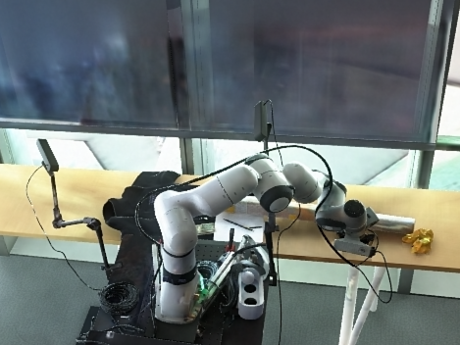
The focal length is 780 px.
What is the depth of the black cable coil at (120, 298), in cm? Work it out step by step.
Physical size: about 15.1 cm
Edges: (98, 298), (139, 298)
Size in the image = 139 - 98 = 41 px
Distance from the camera = focal length * physical size / size in the image = 780 * 15.1 / 41 = 287.3 cm
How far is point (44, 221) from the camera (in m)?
3.407
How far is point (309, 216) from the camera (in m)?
3.170
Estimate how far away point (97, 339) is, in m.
2.624
